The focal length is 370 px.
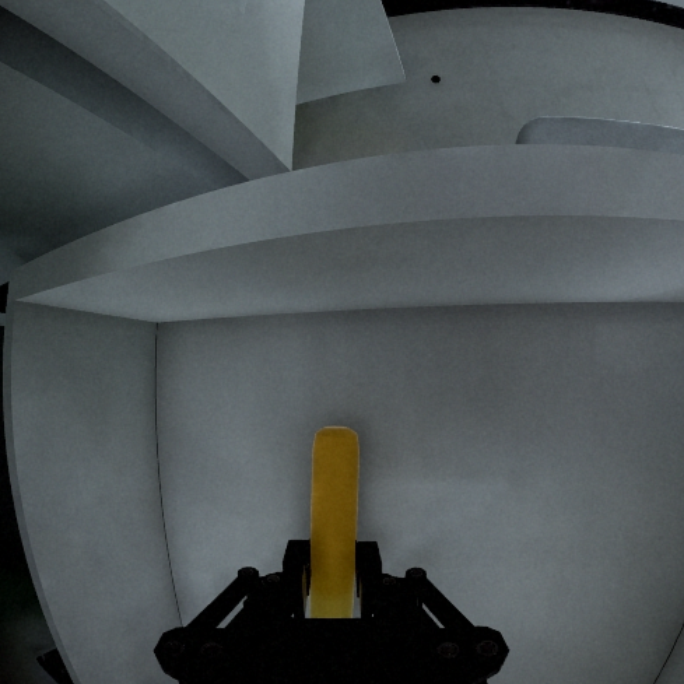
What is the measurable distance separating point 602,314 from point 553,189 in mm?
98

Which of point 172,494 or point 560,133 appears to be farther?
point 560,133

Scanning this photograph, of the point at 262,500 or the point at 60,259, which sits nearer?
the point at 60,259

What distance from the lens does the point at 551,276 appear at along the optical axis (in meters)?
0.088

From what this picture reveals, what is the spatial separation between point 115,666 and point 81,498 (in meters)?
0.106

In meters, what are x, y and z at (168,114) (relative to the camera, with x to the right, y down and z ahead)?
(-0.045, -0.059, 0.075)

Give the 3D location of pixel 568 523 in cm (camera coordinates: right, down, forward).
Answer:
(9.2, 7.4, 11.7)

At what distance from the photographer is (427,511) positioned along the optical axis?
0.136 meters

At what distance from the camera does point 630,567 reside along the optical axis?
10.4 centimetres

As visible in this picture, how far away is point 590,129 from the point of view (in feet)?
1.170

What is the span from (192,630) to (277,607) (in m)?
0.038

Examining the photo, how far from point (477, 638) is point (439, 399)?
8.9 cm

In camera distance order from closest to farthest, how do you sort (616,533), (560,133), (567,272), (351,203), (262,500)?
(351,203) → (567,272) → (616,533) → (262,500) → (560,133)

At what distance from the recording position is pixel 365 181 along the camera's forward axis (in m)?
0.061

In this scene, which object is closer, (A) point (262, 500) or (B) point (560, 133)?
(A) point (262, 500)

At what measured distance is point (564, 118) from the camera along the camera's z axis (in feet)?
1.217

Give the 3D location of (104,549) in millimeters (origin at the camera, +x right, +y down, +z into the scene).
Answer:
(-119, 104, 136)

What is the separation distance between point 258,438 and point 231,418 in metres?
0.017

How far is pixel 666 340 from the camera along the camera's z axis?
10.9 cm

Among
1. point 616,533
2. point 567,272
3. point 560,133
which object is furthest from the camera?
point 560,133

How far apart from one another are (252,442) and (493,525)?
113 millimetres

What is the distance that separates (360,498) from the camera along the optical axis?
14.6 centimetres

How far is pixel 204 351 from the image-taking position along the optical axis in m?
0.175
